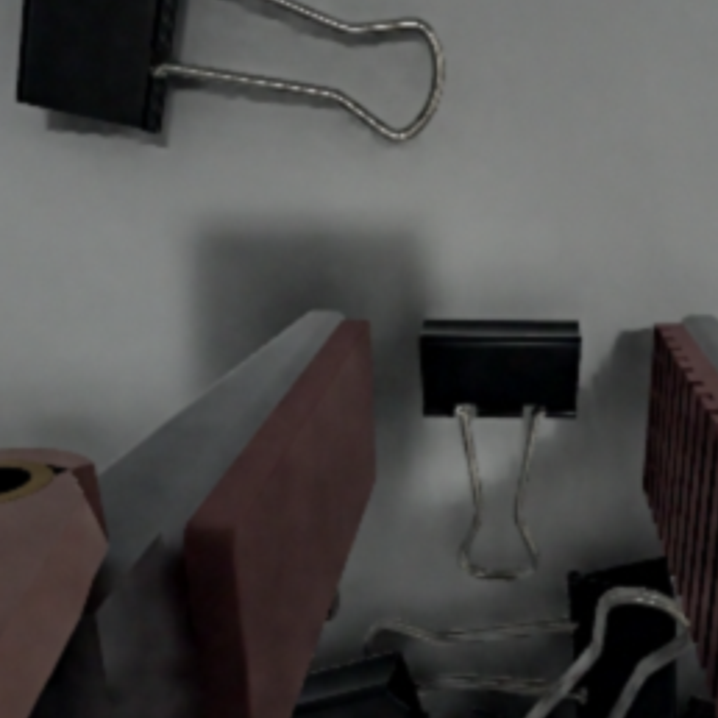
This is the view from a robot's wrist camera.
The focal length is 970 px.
Question: Tell me the horizontal and vertical moves to align the end effector with the small black clip @ (535, 357). Write numbers in words.
Answer: three millimetres to the right, four millimetres up

Question: What would it take, sideways and vertically, for the arm to point at the spot at (391, 304)? Write numbers in words.
Answer: fifteen millimetres to the left, nine millimetres up

Question: Does the spot at (340, 62) lie on the left-hand or right-hand side of the gripper?
Answer: left

Question: How far must I push the gripper forward so the fingertips line up with the small black clip @ (535, 357)? Write numbers in words.
Answer: six millimetres

Question: Would the spot at (340, 62) remain out ahead of the end effector after it moves 30 millimetres forward? Reply YES or NO.
Answer: NO

Question: In the approach direction, what's the distance between the fingertips and the spot at (391, 304)? Write numbers in words.
Answer: thirteen millimetres

